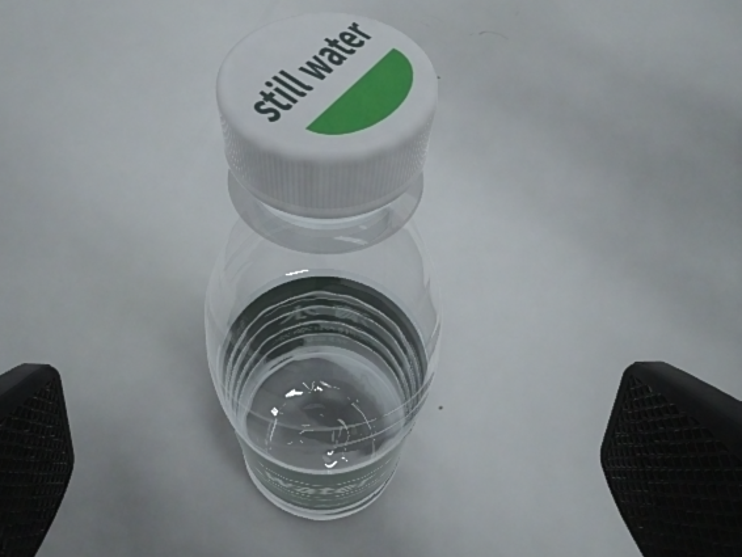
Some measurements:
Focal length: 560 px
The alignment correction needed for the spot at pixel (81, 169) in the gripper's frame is 0.136 meters left and 0.015 meters down.
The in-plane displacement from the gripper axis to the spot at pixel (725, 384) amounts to 0.172 meters right and 0.085 meters down.
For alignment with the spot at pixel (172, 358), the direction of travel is left.
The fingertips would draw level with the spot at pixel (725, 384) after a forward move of 0.128 meters.
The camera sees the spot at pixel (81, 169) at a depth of 0.308 meters.
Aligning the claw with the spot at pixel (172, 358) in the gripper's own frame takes 0.069 meters left and 0.077 meters down.
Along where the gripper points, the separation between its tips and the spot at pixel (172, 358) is 0.137 meters.
